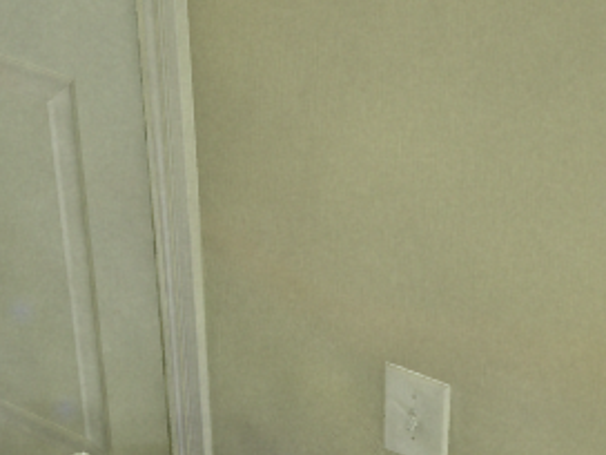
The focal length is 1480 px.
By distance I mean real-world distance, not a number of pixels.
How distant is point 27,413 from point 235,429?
1.315ft

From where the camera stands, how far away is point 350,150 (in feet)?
5.069

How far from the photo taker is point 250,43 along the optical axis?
1.555 metres

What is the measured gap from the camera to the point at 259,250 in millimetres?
1693

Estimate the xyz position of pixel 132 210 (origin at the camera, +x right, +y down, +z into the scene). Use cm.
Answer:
(-20.4, -2.0, 178.8)

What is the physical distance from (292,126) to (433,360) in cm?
30.0

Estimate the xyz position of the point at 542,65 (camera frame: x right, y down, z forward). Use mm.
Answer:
(223, -150, 1364)

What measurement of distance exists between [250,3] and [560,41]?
1.149ft

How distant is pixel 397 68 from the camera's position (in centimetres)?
146.0

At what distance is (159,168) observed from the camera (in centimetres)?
170.7

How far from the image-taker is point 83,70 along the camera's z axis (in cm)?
172.1

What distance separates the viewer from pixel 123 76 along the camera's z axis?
168.9cm

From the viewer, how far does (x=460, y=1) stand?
4.536ft

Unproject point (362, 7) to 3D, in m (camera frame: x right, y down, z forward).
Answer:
(0.058, -0.215, 1.451)

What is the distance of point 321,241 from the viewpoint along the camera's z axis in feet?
5.350
